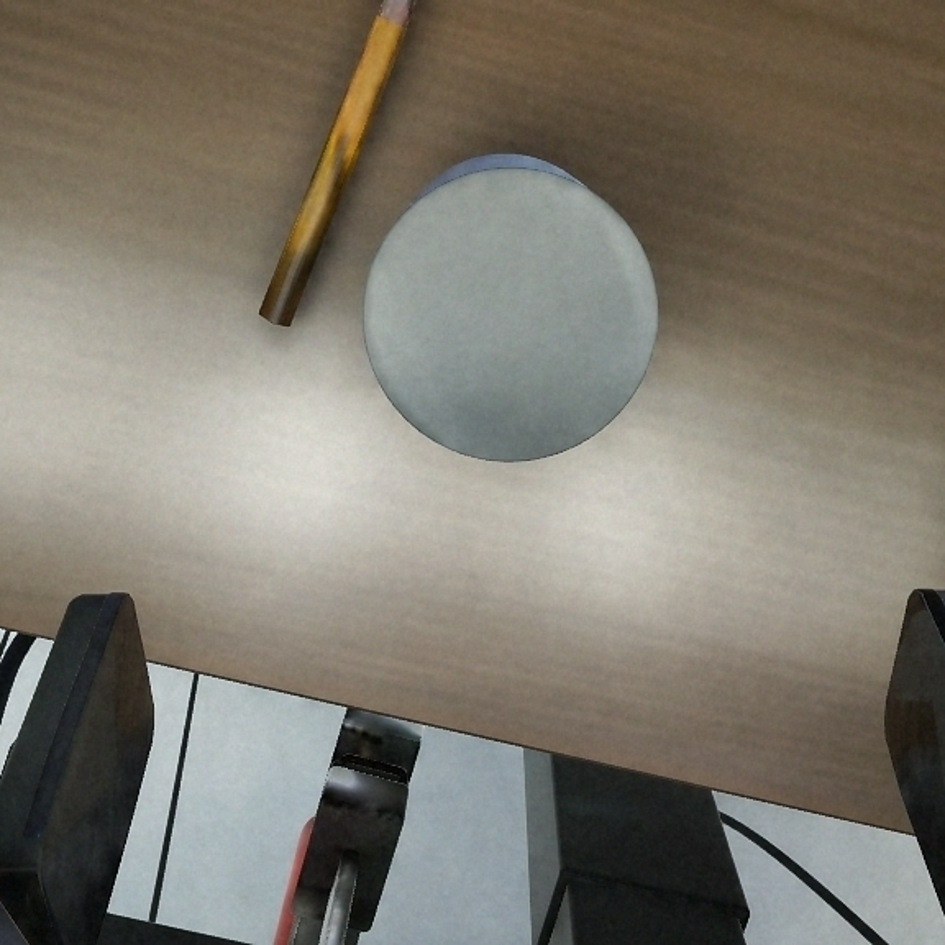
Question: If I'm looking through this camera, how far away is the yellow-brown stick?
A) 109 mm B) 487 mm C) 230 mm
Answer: C) 230 mm

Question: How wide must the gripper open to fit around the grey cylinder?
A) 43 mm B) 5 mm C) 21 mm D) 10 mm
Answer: A) 43 mm

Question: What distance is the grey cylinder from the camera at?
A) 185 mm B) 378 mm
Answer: A) 185 mm

